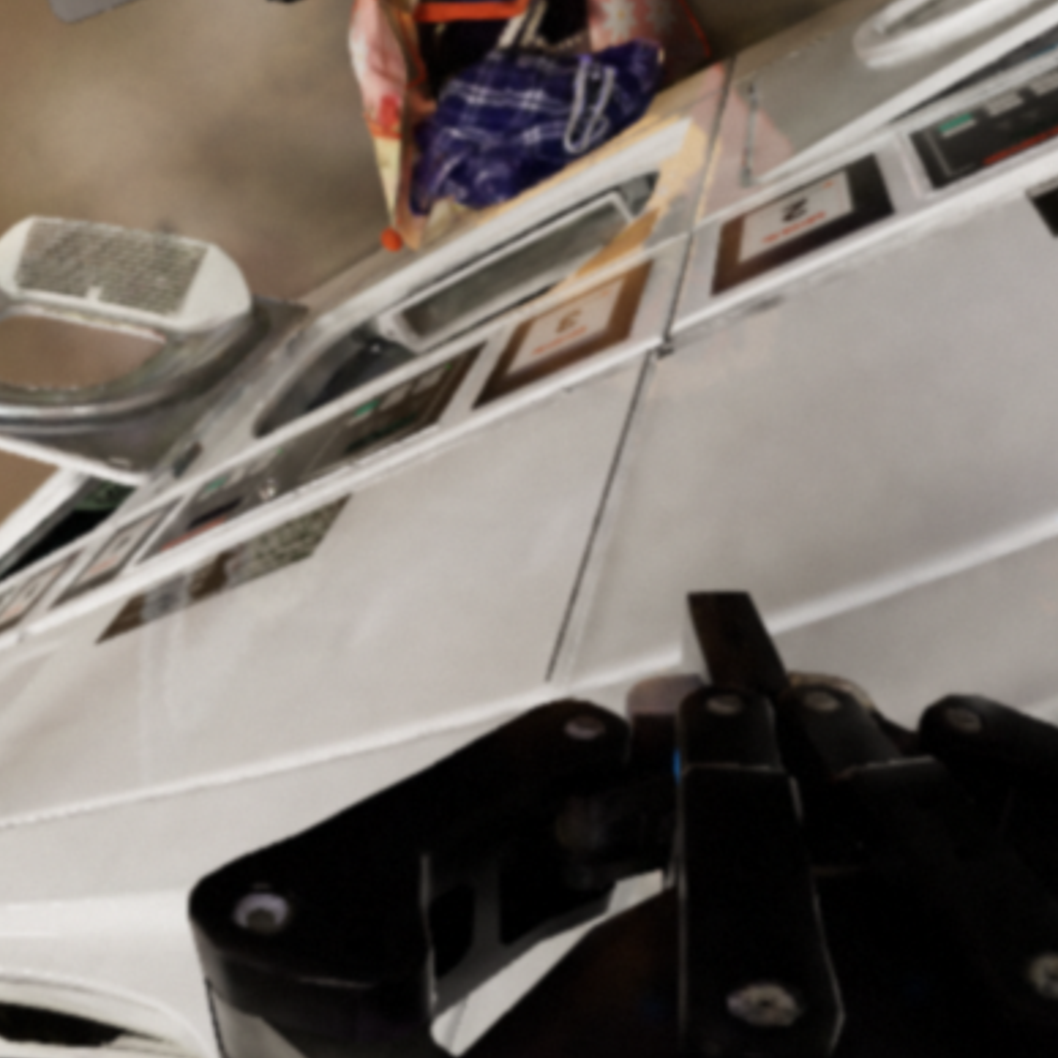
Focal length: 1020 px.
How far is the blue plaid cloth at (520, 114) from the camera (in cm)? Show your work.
Actual size ≈ 39.1 cm
Edges: (409, 175), (656, 41)
Size in pixels = √((656 - 409)² + (175 - 41)²) = 281 px
Depth = focal length · actual size / size in pixels = 1020 · 39.1 / 281 = 141.9 cm
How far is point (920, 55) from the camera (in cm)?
70.3
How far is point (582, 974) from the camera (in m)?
0.08
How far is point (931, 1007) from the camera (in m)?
0.07
